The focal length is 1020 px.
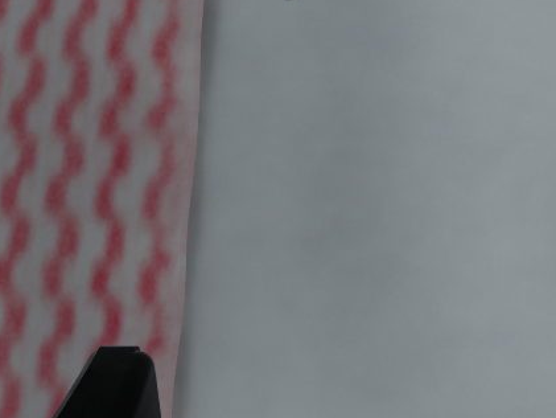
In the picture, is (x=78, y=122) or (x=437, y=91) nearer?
(x=437, y=91)

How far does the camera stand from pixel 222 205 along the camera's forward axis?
0.30 metres

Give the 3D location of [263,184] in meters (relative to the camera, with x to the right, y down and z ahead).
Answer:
(-0.004, -0.007, 0.294)

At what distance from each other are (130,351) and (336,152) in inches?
7.21

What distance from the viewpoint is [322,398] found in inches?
11.10

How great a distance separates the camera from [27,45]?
318mm

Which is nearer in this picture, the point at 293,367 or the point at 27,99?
the point at 293,367

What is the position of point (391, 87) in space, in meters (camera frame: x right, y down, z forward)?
(0.032, -0.034, 0.287)

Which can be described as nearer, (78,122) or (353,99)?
(353,99)

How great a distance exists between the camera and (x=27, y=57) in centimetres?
31.8

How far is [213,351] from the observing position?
0.29 meters

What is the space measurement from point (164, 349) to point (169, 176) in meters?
0.05

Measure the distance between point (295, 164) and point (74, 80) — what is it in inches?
2.89

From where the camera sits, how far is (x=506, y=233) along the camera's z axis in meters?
0.27

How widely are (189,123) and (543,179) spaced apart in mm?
103

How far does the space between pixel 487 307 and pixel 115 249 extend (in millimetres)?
109

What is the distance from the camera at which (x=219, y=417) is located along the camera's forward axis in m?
0.29

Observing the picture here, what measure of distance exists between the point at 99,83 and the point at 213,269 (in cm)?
6.6

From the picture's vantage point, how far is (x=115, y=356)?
11.1 cm

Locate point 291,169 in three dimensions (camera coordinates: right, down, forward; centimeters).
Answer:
(0.4, -1.1, 29.2)

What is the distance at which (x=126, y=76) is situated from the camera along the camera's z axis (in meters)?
0.31
